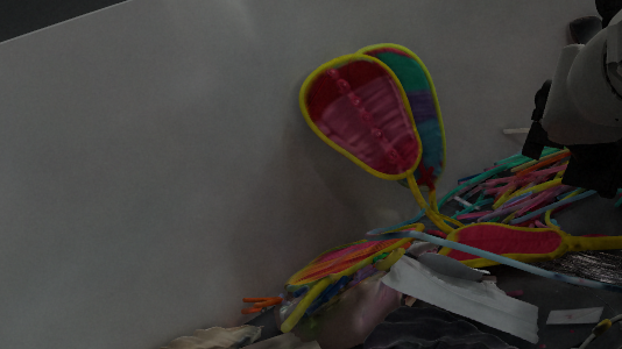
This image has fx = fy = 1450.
The real-world distance between point <553, 216> and the long light blue strand located at <424, 236> is approximately 36 centimeters.
Checking point <569, 215> against the long light blue strand located at <424, 236>, the one with less depth is the long light blue strand located at <424, 236>.
Looking at point <456, 322> and point <404, 178>, the camera sits closer to point <456, 322>.
Along the camera's viewing axis, point <564, 293> is 169 centimeters out.
